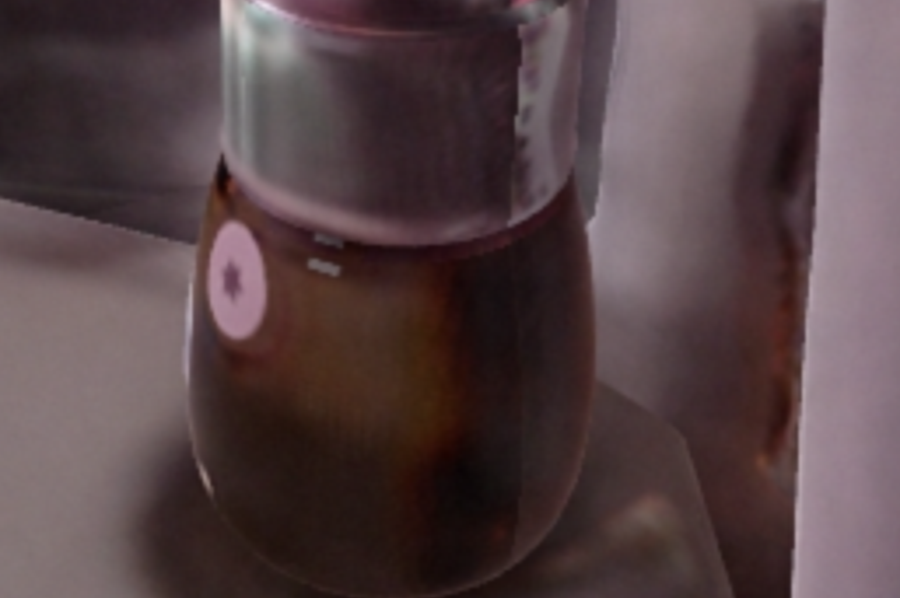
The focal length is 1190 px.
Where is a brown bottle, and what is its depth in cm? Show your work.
Pixel: (348, 428)
Endpoints: (185, 371), (595, 387)
Span in pixels = √((595 - 185)² + (387 - 371)²) = 410 px
Actual span ≈ 7.7 cm
Distance = focal length · actual span / span in pixels = 1190 · 7.7 / 410 = 22.3 cm
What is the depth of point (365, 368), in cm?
19.9
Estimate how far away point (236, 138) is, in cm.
20.1
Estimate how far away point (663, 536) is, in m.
0.254
